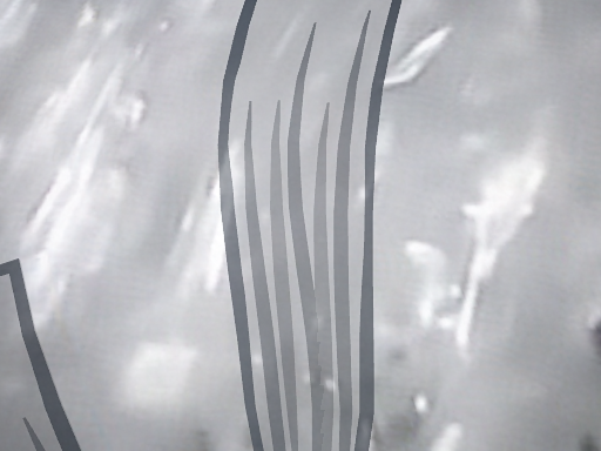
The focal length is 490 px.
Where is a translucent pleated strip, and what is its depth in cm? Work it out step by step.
Position in the image: (322, 341)
Edges: (221, 218), (373, 228)
Span in the image = √((373 − 221)² + (228 − 218)²) = 152 px
Physical span ≈ 3.1 cm
Depth = focal length × physical span ÷ span in the image = 490 × 3.1 ÷ 152 = 10.0 cm
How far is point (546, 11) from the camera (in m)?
0.12
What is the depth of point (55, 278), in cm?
10.4
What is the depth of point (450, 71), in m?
0.11
